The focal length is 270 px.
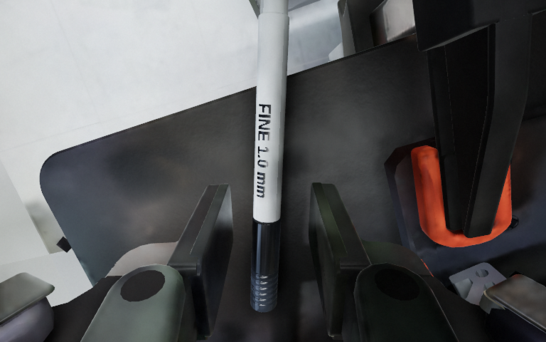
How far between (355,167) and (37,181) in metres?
1.188

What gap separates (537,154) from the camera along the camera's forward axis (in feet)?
0.321

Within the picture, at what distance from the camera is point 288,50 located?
778mm

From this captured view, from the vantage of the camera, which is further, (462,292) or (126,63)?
(126,63)

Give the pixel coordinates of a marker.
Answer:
(269, 18)

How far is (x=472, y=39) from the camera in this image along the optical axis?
2.73 inches

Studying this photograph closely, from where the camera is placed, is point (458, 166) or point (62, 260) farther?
point (62, 260)

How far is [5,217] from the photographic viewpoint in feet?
3.249

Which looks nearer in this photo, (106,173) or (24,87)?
(106,173)

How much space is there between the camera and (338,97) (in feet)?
0.358

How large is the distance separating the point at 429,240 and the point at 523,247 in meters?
0.036

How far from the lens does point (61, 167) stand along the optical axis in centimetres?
12.6

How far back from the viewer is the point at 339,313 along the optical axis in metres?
0.055

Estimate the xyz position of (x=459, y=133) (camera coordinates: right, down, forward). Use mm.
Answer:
(58, -12, 85)

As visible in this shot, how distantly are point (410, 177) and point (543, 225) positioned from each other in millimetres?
55

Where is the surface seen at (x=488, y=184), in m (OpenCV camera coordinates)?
(0.063, 0.004, 0.080)

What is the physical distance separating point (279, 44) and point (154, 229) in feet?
0.328

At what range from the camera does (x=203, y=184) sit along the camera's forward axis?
123mm
